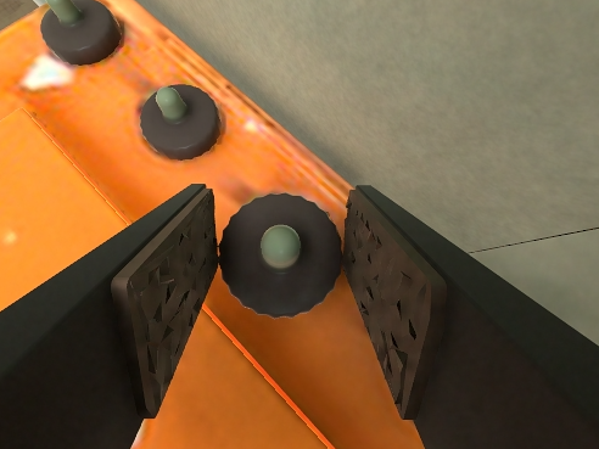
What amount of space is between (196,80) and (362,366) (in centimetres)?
14.9

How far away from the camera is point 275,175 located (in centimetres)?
12.6

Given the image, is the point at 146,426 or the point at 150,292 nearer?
the point at 150,292

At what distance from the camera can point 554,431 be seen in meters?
0.02

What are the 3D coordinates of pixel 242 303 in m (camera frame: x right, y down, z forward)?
(-0.016, 0.020, 0.074)

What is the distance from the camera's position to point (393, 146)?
9.6 centimetres

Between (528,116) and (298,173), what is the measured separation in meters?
0.08

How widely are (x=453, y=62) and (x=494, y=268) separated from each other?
78 millimetres

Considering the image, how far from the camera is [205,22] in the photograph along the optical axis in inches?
4.75

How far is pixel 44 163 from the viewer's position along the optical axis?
114mm

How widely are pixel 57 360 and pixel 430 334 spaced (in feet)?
0.13

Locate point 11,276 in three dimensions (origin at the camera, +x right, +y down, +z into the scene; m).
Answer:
(-0.113, 0.020, 0.104)

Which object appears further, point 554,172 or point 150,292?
point 554,172

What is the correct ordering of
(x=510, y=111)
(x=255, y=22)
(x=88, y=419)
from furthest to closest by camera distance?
(x=255, y=22), (x=510, y=111), (x=88, y=419)

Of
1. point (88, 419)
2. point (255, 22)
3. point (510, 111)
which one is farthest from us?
point (255, 22)

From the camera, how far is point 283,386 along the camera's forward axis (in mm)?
108

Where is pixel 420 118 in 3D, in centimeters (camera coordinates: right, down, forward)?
(3.3, -3.0, 7.9)

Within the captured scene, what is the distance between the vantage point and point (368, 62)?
76 millimetres

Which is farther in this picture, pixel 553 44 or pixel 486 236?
pixel 486 236

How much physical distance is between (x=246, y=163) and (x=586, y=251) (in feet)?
0.38

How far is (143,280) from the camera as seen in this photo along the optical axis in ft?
0.12

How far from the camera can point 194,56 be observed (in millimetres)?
137
